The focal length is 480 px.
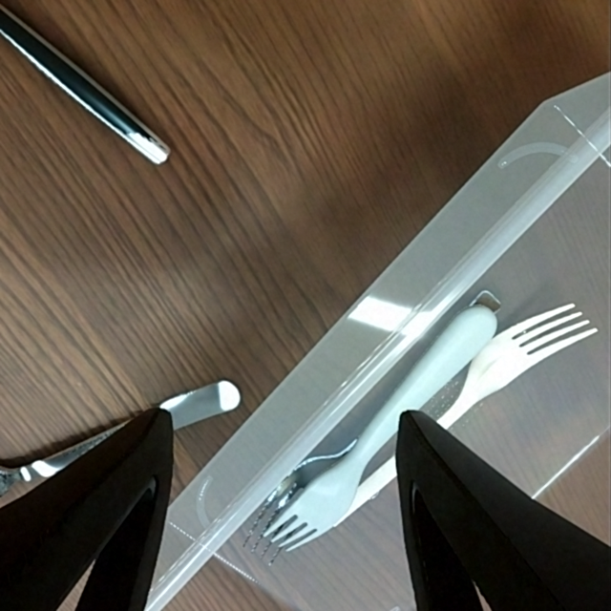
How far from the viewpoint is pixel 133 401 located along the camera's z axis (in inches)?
9.51

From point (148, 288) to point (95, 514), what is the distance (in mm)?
177

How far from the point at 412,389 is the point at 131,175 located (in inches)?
6.46

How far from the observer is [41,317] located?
0.23 m

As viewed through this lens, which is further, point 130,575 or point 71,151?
point 71,151

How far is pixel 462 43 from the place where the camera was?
20.9 cm

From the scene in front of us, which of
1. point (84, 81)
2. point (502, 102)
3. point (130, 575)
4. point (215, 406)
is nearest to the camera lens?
point (130, 575)

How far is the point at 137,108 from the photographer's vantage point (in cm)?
20.7

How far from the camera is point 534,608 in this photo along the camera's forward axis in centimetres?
4.4

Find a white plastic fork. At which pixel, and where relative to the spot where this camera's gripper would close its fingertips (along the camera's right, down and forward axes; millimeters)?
(320, 500), offset (11, 68, 132)

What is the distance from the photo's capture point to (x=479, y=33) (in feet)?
0.69

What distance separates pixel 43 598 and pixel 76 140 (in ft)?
0.66

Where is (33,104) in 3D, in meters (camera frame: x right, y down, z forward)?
(-0.116, -0.086, 0.204)

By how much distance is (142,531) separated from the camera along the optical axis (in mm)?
82

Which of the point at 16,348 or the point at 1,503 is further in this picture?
the point at 1,503

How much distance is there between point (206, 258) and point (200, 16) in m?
0.10

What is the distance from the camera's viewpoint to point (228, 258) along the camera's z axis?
226 mm

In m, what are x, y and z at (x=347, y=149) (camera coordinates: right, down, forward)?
(0.019, -0.071, 0.217)
